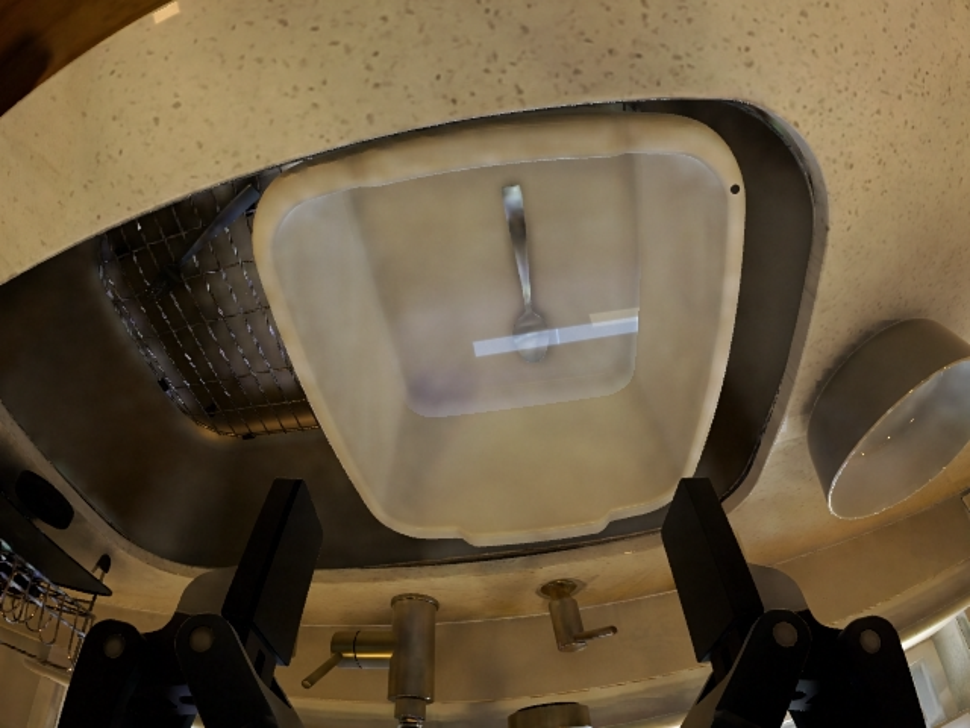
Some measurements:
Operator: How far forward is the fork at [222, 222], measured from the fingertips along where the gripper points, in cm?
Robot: ~35.1 cm
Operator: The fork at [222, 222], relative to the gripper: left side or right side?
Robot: left
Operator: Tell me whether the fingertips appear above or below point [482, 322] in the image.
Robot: below
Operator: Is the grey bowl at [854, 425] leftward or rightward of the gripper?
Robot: right
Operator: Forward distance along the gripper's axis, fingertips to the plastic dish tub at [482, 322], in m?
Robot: ~0.342 m
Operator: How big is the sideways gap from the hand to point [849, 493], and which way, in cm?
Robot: 31.5 cm to the right
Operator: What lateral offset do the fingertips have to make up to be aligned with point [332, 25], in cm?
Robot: 6.7 cm to the left
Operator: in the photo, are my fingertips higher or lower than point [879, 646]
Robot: higher
